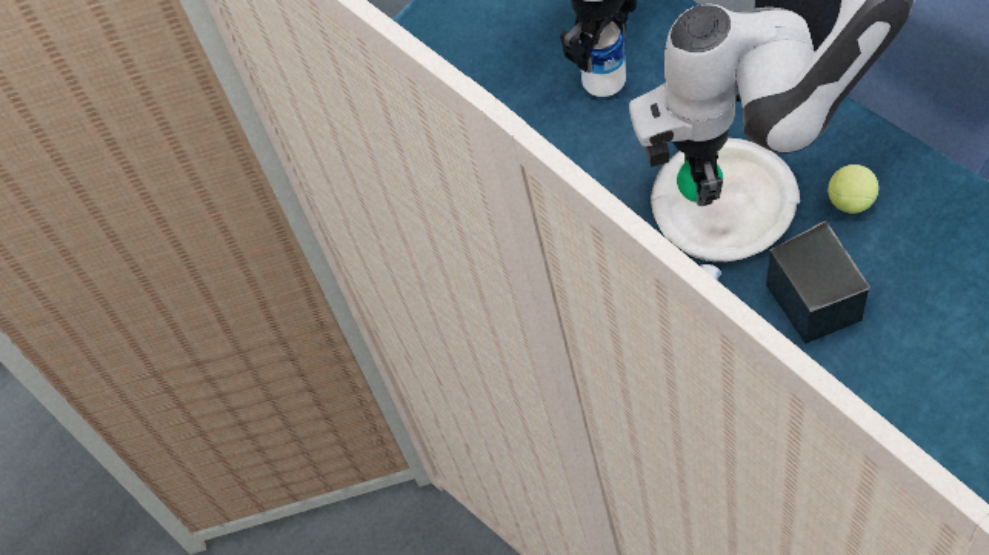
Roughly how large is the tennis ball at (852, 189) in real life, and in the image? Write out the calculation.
Physical size ≈ 6.6 cm
Edges: (827, 189), (877, 189)
Size in pixels = 877 − 827 = 50 px
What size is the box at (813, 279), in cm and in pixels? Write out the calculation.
Physical size ≈ 14.5 cm
Edges: (787, 239), (845, 327)
Size in pixels = √((845 − 787)² + (327 − 239)²) = 105 px
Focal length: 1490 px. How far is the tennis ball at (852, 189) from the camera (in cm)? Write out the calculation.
Distance = focal length × physical size ÷ size in pixels = 1490 × 6.6 ÷ 50 = 196.7 cm
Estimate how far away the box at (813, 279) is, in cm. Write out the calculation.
Distance = focal length × physical size ÷ size in pixels = 1490 × 14.5 ÷ 105 = 205.8 cm
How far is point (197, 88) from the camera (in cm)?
162.9
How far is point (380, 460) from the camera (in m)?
2.683
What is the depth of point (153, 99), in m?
1.627
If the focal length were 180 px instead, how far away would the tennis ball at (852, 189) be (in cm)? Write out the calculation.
Distance = focal length × physical size ÷ size in pixels = 180 × 6.6 ÷ 50 = 23.8 cm
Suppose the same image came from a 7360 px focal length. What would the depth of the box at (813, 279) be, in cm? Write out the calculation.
Distance = focal length × physical size ÷ size in pixels = 7360 × 14.5 ÷ 105 = 1016.4 cm
